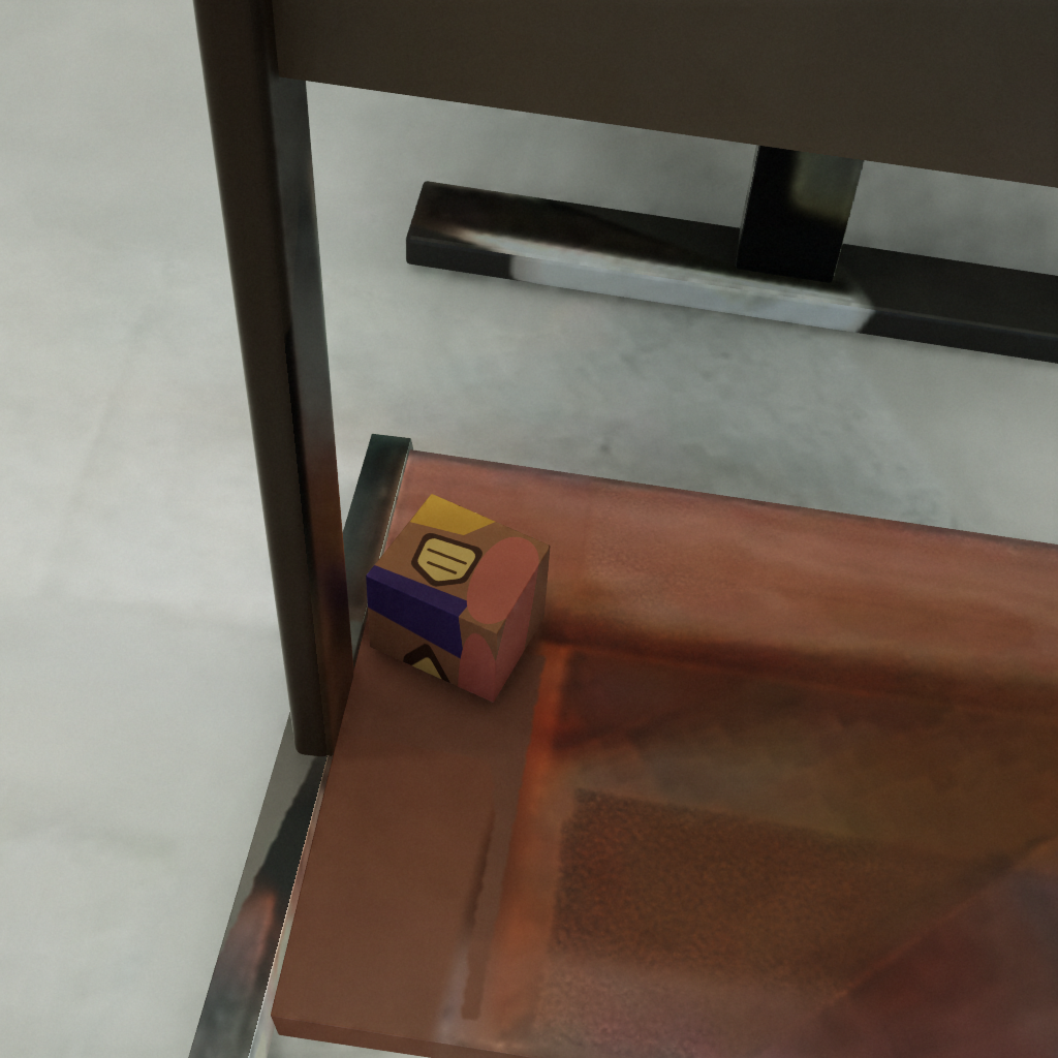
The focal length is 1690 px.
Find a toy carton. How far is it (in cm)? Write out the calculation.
Position in the image: (466, 603)
Edge pixels: (421, 670), (489, 519)
Size in pixels = sqrt((489 - 421)^2 + (670 - 519)^2) = 166 px
True size ≈ 10.2 cm
Depth = focal length * true size / size in pixels = 1690 * 10.2 / 166 = 103.8 cm
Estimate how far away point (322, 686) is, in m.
0.934
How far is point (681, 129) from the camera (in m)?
0.628
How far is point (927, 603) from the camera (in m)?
1.083
